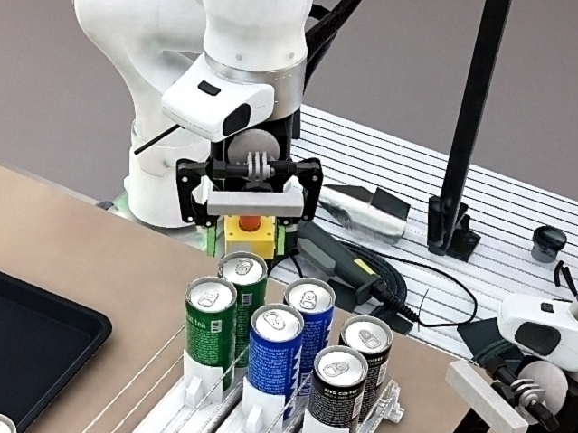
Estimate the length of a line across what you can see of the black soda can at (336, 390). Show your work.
Real size ≈ 8.1 cm
Endpoints: (329, 426), (345, 346)
Size in the image = √((345 - 329)² + (426 - 346)²) = 82 px
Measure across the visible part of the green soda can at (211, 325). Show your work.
Real size ≈ 9.6 cm
Endpoints: (211, 276), (211, 367)
Size in the image = 367 - 276 = 91 px
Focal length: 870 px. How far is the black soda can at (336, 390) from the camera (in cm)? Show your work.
Depth = focal length × real size / size in the image = 870 × 8.1 / 82 = 85.9 cm
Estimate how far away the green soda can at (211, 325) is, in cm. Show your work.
Depth = focal length × real size / size in the image = 870 × 9.6 / 91 = 91.8 cm
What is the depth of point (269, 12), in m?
0.68
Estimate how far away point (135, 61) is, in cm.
120.0
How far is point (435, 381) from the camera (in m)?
1.00
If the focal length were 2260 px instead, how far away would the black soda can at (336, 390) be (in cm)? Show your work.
Depth = focal length × real size / size in the image = 2260 × 8.1 / 82 = 223.2 cm
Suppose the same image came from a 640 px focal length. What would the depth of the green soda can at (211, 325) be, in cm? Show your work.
Depth = focal length × real size / size in the image = 640 × 9.6 / 91 = 67.5 cm
